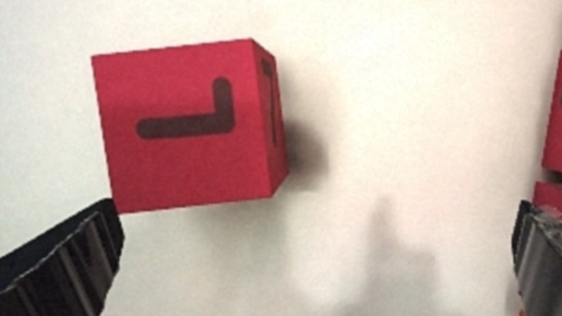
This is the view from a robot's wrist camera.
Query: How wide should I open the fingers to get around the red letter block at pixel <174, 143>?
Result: 6.1 centimeters
